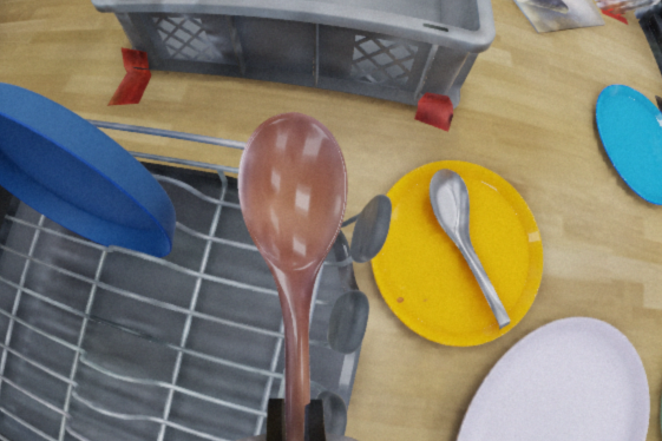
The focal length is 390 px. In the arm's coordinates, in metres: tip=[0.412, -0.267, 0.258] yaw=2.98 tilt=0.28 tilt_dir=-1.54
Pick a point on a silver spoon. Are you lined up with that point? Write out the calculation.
Silver spoon: pixel (447, 211)
Spot straight below the gripper: (303, 379)
Error right in the picture ≈ 0.136 m
Error up in the picture ≈ 0.144 m
Picture right, in the arm's axes = (cos(yaw), sin(yaw)) = (cos(2.98), sin(2.98)) = (-0.987, 0.161)
Picture up, in the arm's axes = (-sin(yaw), cos(yaw)) = (-0.161, -0.987)
Move = error right · picture right + error up · picture up = 0.136 · (-0.987, 0.161) + 0.144 · (-0.161, -0.987) = (-0.157, -0.120) m
Goal = tip + move = (0.412, -0.267) + (-0.157, -0.120) = (0.255, -0.387) m
Distance to move = √((-0.157)² + (-0.120)²) = 0.198 m
Lined up (within 0.02 m)? 0.198 ≥ 0.02, so no
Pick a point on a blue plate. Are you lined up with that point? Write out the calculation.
Blue plate: pixel (102, 197)
Spot straight below the gripper: (303, 379)
Error right in the picture ≈ -0.145 m
Error up in the picture ≈ 0.128 m
Picture right, in the arm's axes = (cos(yaw), sin(yaw)) = (cos(2.98), sin(2.98)) = (-0.987, 0.161)
Picture up, in the arm's axes = (-sin(yaw), cos(yaw)) = (-0.161, -0.987)
Move = error right · picture right + error up · picture up = -0.145 · (-0.987, 0.161) + 0.128 · (-0.161, -0.987) = (0.123, -0.150) m
Goal = tip + move = (0.412, -0.267) + (0.123, -0.150) = (0.535, -0.417) m
Distance to move = √(0.123² + (-0.150)²) = 0.194 m
Lined up (within 0.02 m)? 0.194 ≥ 0.02, so no
